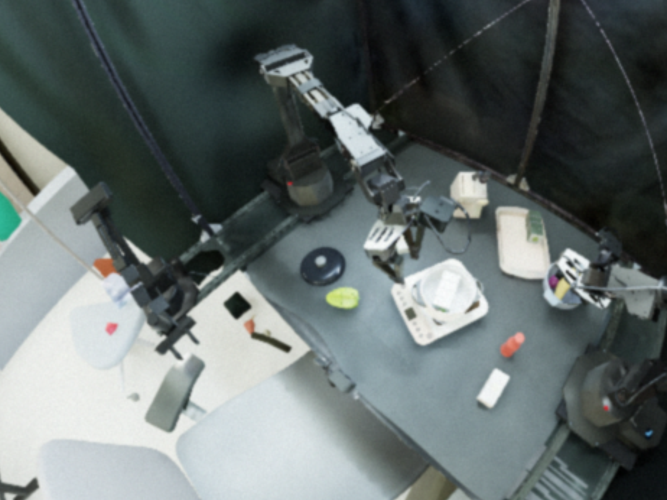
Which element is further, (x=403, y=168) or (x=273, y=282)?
(x=403, y=168)

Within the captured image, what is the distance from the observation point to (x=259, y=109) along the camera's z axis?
2.751 feet

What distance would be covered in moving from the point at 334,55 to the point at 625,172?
897 millimetres

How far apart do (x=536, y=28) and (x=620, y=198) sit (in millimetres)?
475

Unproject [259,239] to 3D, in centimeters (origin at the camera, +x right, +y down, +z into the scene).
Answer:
(-21.4, -3.1, 84.9)

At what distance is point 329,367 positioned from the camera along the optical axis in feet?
1.962

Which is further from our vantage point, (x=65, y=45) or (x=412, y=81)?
(x=412, y=81)

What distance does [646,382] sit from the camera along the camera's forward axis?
264 millimetres

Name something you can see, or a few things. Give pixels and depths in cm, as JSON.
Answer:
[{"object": "white rectangular block", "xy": [497, 388], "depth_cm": 48.2}, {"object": "black pot lid", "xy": [321, 272], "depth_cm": 72.7}, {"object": "tray", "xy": [530, 260], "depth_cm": 65.0}]

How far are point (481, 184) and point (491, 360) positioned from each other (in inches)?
16.27

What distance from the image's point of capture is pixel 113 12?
369mm

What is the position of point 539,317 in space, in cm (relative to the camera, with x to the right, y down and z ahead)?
(47.0, 15.3, 56.6)

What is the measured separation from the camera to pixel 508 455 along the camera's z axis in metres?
0.414

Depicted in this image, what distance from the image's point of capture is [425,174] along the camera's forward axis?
89.5 centimetres

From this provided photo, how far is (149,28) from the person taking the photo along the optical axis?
0.440 metres

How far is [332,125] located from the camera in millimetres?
453

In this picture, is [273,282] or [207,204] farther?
[207,204]

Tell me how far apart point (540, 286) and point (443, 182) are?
421 mm
